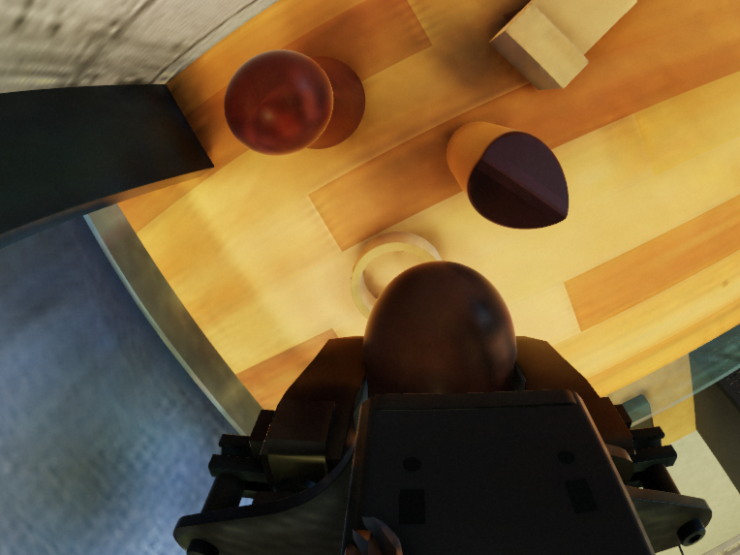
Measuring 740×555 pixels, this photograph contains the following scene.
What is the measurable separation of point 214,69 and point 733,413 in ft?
2.393

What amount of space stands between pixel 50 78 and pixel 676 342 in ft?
0.967

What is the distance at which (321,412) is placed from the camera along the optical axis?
0.267 feet

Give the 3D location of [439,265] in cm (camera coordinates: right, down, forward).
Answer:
(1.6, -0.3, 9.9)

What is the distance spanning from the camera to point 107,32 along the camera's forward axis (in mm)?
96

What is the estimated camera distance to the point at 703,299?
0.184 metres

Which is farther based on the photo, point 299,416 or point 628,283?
point 628,283

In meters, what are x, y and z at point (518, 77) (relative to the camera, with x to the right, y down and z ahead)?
(0.058, -0.082, 0.156)

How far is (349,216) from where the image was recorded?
0.609ft

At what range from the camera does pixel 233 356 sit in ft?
0.720

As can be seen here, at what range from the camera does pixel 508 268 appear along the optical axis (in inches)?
7.41

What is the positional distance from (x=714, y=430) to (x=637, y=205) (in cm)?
68.0

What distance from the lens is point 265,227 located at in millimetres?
191

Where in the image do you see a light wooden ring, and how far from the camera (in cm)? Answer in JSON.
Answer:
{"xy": [432, 255], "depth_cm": 17.3}

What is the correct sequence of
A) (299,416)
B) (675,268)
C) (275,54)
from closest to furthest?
(299,416) → (275,54) → (675,268)

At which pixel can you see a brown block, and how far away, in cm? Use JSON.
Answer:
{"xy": [524, 175], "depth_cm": 10.1}

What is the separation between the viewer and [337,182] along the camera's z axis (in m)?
0.180

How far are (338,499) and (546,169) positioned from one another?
0.302 feet

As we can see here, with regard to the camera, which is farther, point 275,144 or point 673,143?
point 673,143
